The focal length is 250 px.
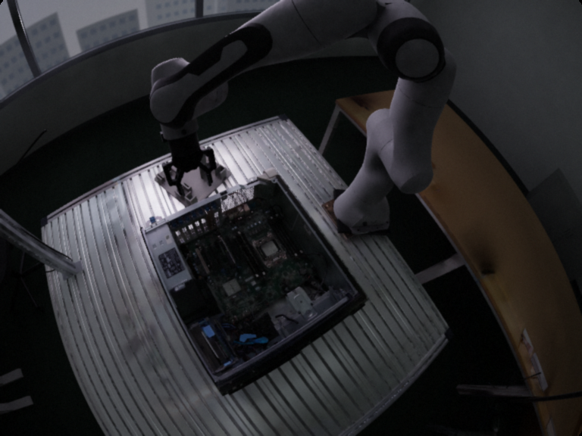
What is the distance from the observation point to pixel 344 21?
0.885 feet

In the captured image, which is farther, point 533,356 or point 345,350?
point 533,356

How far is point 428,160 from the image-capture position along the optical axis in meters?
0.500

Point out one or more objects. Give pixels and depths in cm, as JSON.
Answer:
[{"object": "computer component", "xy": [216, 347], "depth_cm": 47.6}]

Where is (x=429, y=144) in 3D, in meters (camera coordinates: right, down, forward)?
(0.310, -0.165, 0.482)

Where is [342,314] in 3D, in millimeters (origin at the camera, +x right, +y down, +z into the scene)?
(123, 230, 553)

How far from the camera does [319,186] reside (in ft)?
3.076

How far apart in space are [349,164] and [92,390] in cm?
229.4

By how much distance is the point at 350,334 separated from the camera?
0.709m

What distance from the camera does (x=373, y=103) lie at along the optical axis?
1449 mm

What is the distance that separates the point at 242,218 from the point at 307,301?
1.112 feet

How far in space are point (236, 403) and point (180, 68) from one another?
0.847 metres

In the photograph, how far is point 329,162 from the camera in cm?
213.9

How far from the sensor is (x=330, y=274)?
2.243 feet

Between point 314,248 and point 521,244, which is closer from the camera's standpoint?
point 314,248

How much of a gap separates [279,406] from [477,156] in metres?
1.963

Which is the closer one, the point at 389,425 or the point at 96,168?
the point at 389,425

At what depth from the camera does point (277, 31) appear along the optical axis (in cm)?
28.6
